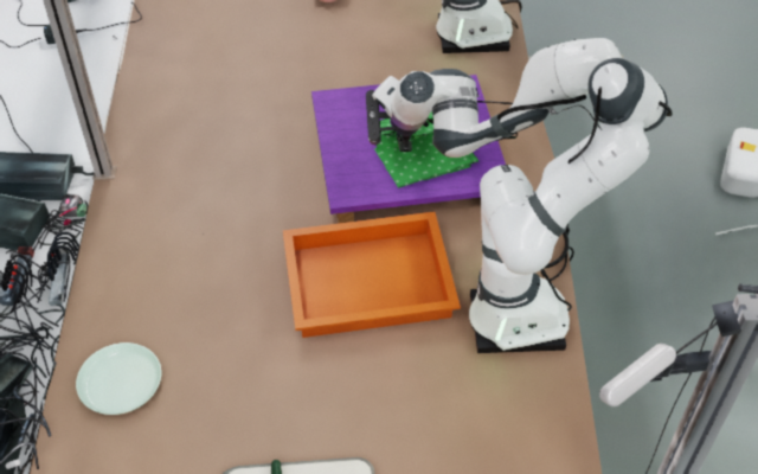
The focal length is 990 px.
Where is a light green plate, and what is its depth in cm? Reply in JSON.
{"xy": [108, 386], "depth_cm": 215.8}
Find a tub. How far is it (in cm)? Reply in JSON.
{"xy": [346, 260], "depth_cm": 238.8}
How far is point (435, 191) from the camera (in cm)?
242.1
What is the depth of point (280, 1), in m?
3.073
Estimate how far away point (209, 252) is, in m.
2.410
